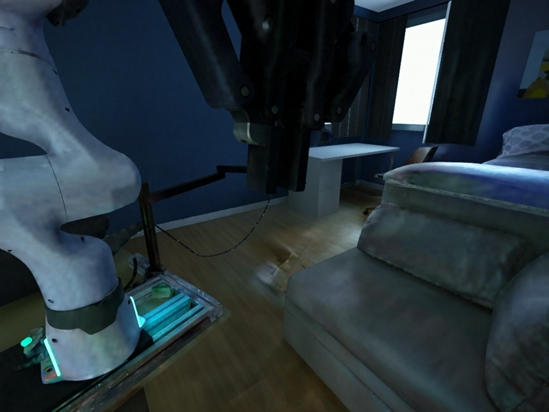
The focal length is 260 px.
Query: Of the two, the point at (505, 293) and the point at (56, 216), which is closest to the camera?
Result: The point at (56, 216).
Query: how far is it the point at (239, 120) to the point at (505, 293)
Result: 123.3cm.
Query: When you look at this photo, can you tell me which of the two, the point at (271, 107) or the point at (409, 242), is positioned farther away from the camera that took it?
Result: The point at (409, 242).
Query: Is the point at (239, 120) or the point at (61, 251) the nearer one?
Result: The point at (239, 120).
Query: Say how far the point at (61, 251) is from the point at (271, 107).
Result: 43.8cm.
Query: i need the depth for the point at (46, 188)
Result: 37.1cm.
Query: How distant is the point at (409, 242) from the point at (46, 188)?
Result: 140.2cm.
